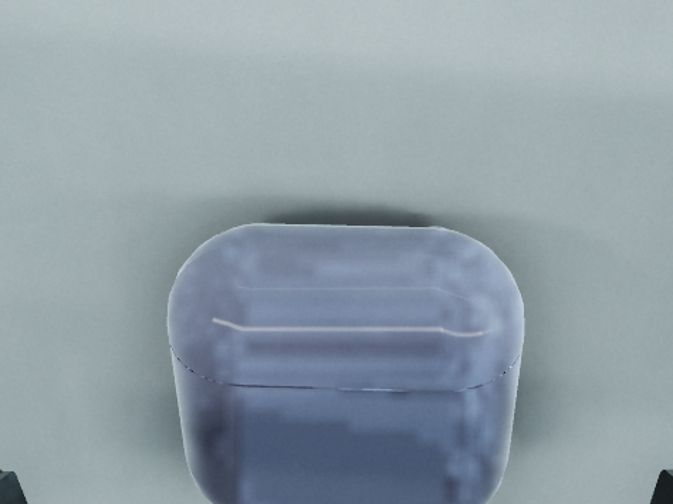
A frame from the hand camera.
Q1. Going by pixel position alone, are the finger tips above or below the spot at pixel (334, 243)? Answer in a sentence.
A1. In the picture, the finger tips are below the spot at pixel (334, 243).

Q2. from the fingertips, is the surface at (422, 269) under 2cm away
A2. no

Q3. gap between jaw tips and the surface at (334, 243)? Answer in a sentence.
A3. The distance separating the surface at (334, 243) from the fingertips is 3.1cm.

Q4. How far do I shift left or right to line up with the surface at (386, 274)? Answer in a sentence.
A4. The off-center distance of the surface at (386, 274) from the gripper centerline is 0.6cm right.

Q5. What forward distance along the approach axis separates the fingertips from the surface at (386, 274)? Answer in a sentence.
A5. The forward offset of the surface at (386, 274) from the gripper's fingertips along the approach axis is 0.6cm.

